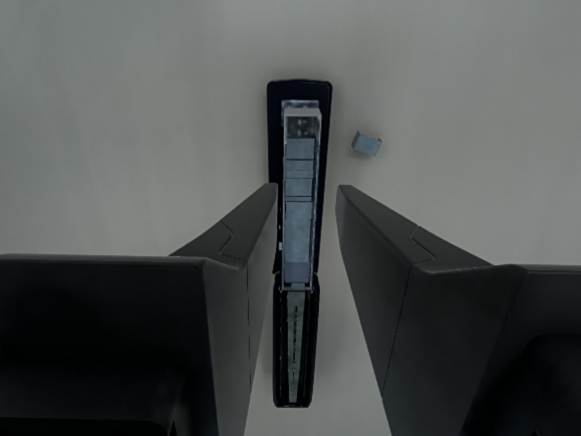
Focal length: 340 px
Question for the scene: gripper goes 100 mm ahead in its facing direction — is point 281,95 still beyond it? Write 1 for yes and 0 for no. 0
Is point 279,181 at a distance of less than 92 mm from the tips of the gripper fingers? Write 1 for yes and 0 for no. 1
What move do the gripper fingers need, in their own frame, to reach point 274,84? [mm] left by 12 mm, up by 25 mm, forward by 66 mm
Gripper-to-point 281,95 alignment offset, please. [mm] left by 9 mm, up by 20 mm
